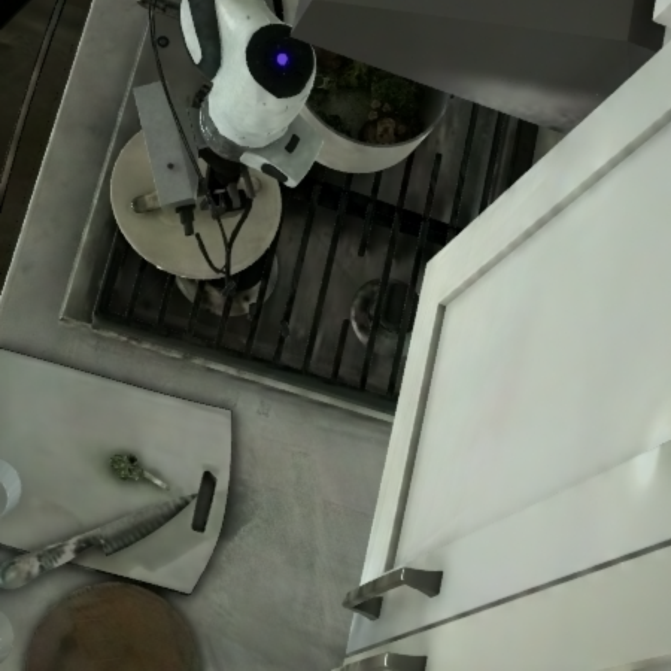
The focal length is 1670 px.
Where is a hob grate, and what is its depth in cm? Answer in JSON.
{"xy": [127, 328], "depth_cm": 188.6}
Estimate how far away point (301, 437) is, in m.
1.96
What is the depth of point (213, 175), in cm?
184.1
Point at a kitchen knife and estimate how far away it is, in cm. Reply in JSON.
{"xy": [142, 528], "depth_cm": 185.7}
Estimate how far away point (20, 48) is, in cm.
301.7
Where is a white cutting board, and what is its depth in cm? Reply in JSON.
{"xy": [176, 448], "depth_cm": 190.1}
